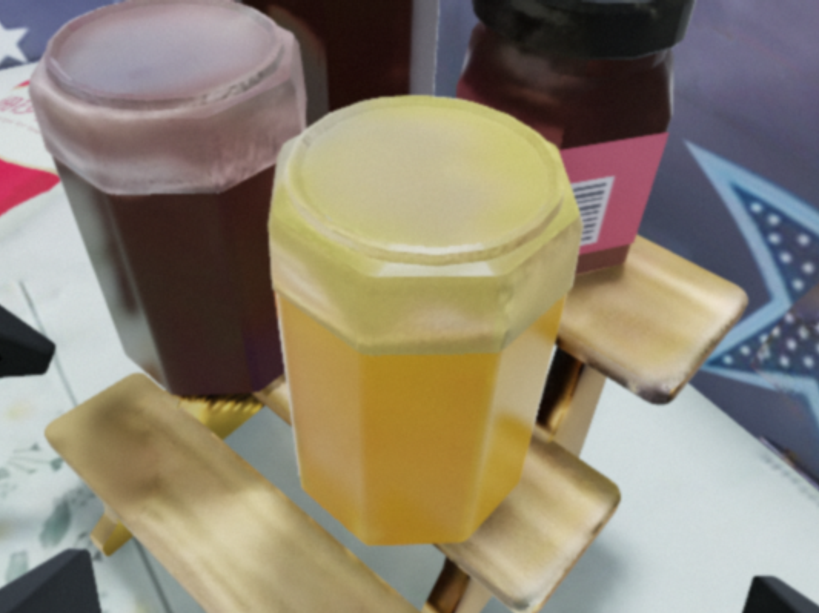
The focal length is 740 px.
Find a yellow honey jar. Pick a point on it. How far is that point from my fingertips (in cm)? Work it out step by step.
Where the fingertips would meet: pixel (422, 594), depth ≈ 10.7 cm
Yellow honey jar: pixel (395, 447), depth ≈ 17.6 cm
Ahead = object depth - fingertip depth = 17.6 - 10.7 = 6.9 cm
Right of the fingertips ≈ -0.7 cm
Down from the fingertips ≈ -0.8 cm
Total distance = √(ahead² + right² + down²) = √(6.9² + (-0.7)² + (-0.8)²) = 7.0 cm
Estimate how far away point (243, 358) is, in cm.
23.4
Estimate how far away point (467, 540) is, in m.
0.22
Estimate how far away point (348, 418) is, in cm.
17.3
